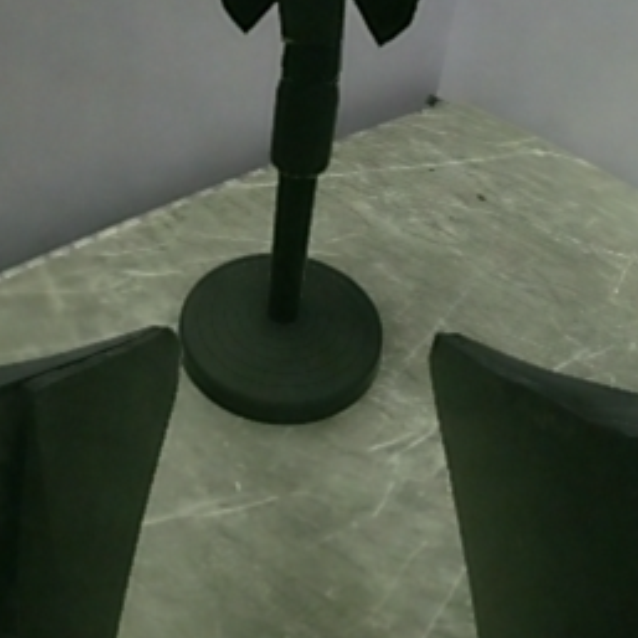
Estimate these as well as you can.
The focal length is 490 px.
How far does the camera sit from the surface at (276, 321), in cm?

24.5 cm

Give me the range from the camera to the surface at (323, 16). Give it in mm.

99 mm

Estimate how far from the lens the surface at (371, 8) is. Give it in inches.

4.5 in

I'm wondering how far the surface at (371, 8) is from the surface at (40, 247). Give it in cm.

30.5 cm

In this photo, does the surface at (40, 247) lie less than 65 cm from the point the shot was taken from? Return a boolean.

true

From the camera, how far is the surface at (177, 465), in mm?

208 mm

